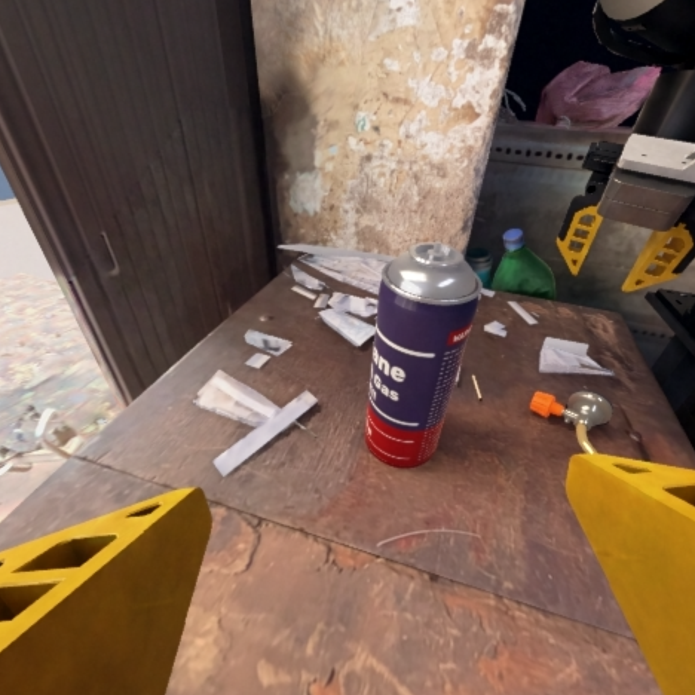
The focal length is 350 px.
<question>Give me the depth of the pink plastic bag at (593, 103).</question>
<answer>Roughly 0.609 m.</answer>
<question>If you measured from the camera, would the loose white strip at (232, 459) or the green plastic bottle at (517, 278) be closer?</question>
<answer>It's the loose white strip.</answer>
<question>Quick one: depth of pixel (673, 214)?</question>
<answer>It's 0.181 m away.</answer>
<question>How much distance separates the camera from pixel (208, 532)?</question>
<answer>Around 0.098 m.</answer>
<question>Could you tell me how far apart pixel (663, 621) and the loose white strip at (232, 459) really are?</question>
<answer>~0.276 m</answer>
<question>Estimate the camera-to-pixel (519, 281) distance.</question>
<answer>It's about 0.533 m away.</answer>
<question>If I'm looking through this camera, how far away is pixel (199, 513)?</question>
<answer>Depth: 0.094 m.</answer>
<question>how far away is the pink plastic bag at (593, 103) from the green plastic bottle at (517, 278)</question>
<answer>Roughly 0.404 m.</answer>
